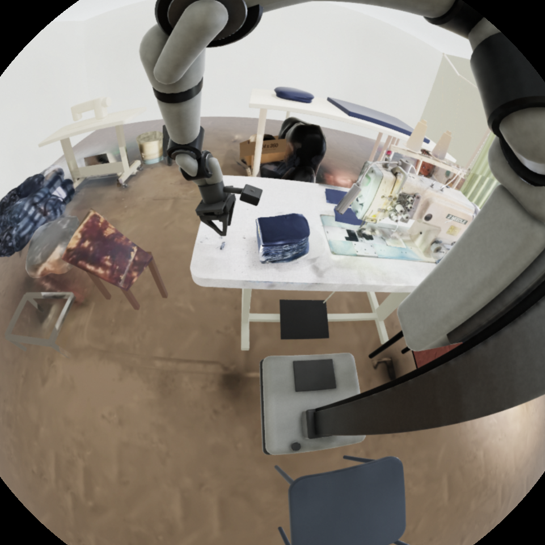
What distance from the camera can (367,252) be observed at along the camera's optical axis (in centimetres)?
68.4

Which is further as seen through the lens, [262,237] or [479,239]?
[262,237]

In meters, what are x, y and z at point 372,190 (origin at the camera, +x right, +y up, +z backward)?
(0.269, 0.221, -0.556)

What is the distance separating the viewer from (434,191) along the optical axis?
0.546m

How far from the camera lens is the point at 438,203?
0.558 metres

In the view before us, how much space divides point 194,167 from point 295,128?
1.901 meters

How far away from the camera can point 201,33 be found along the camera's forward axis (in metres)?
0.100

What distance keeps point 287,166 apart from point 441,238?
169.3cm

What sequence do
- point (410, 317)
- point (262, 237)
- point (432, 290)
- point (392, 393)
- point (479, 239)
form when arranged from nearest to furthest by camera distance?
1. point (479, 239)
2. point (432, 290)
3. point (410, 317)
4. point (392, 393)
5. point (262, 237)

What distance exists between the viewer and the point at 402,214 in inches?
22.62

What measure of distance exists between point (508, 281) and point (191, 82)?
41.3cm

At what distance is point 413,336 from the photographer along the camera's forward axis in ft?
1.008

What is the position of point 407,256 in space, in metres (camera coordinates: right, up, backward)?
(0.465, 0.056, -0.706)

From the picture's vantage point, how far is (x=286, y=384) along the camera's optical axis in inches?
37.58

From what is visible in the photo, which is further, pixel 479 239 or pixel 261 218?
pixel 261 218

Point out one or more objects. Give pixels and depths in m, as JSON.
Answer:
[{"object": "beige cone", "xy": [441, 149], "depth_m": 0.692}, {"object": "sewing machine plate", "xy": [346, 236], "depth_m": 0.716}]

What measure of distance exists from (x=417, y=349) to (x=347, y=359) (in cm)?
82.7

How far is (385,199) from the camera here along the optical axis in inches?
22.67
